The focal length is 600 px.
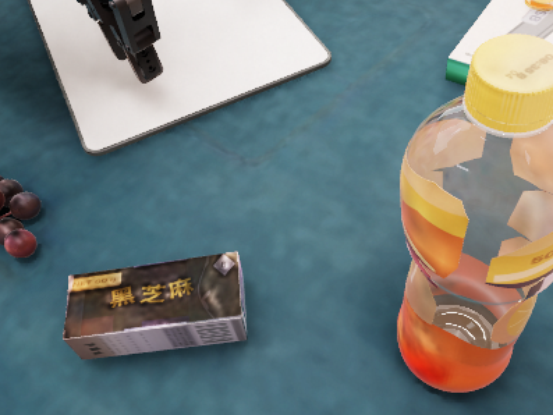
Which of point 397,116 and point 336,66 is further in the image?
point 336,66

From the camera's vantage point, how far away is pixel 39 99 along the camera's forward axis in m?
0.552

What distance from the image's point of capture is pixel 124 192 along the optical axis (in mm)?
470

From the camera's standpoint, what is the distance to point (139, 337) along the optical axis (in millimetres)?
362

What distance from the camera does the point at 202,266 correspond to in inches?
14.69

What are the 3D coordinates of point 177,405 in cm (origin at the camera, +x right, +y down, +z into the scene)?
(-5.8, 11.8, 35.9)

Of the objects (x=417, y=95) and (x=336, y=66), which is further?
(x=336, y=66)

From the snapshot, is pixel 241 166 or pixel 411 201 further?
pixel 241 166

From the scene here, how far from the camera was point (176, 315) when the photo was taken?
356 mm

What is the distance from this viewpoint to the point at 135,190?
47.0 centimetres

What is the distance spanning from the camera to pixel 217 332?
0.365m

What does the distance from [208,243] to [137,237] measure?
53 mm

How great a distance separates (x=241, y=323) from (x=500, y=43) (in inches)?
8.80

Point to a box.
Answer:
[107, 315]

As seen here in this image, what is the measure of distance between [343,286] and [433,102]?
0.187 meters

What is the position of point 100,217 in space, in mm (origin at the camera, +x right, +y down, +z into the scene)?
(-131, 8, 457)

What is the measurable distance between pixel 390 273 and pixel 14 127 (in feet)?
1.144

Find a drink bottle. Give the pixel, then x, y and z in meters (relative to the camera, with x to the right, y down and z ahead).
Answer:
[477, 177], at (0.068, -0.010, 0.204)

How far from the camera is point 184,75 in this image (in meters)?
0.540
